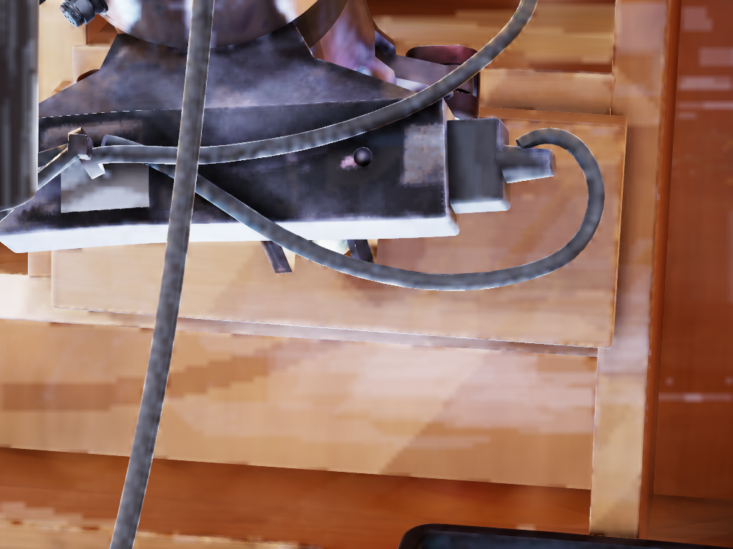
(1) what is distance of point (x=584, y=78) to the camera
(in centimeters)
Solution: About 102.9 cm
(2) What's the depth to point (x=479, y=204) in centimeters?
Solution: About 81.5 cm
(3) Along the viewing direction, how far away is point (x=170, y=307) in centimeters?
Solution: About 57.7 cm
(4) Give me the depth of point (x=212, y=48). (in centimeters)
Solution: About 84.6 cm
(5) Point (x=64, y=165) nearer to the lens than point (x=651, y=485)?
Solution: Yes
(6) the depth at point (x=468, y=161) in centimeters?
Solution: About 81.5 cm
